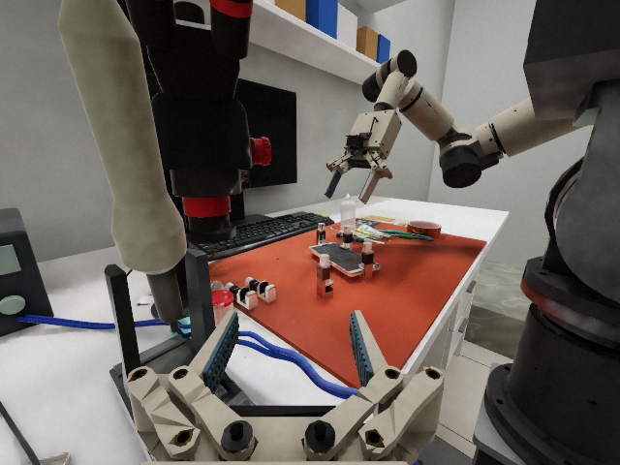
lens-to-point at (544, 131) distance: 0.496 m
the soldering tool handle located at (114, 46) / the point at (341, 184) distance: 1.273 m
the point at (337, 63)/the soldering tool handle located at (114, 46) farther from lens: the point at (337, 63)
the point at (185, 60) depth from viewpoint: 0.231 m
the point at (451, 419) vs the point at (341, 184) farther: the point at (341, 184)
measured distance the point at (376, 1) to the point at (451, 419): 1.798 m
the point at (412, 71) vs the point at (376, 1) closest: the point at (412, 71)
